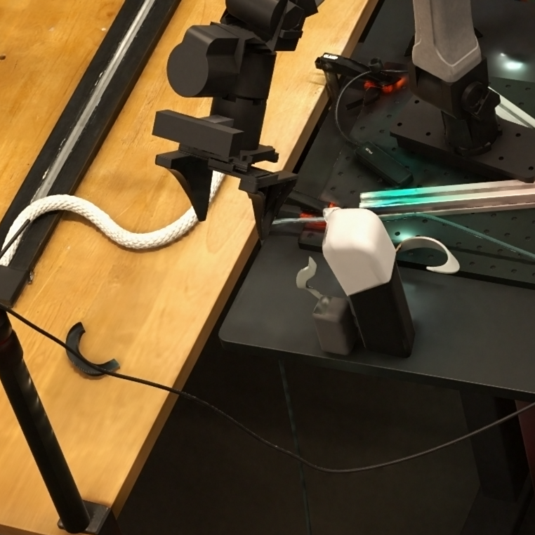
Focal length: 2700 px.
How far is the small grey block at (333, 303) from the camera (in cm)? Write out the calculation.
Actual size ~ 3.9 cm
Edge pixels: (313, 311), (345, 299)
Apparent size = sqrt((345 - 313)**2 + (311 - 299)**2) = 34 px
Distance from the camera = focal length * actual size / apparent size = 2700 * 3.9 / 34 = 309.7 cm
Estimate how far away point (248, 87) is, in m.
2.80
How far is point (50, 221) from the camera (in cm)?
329.9
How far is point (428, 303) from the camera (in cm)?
309.3
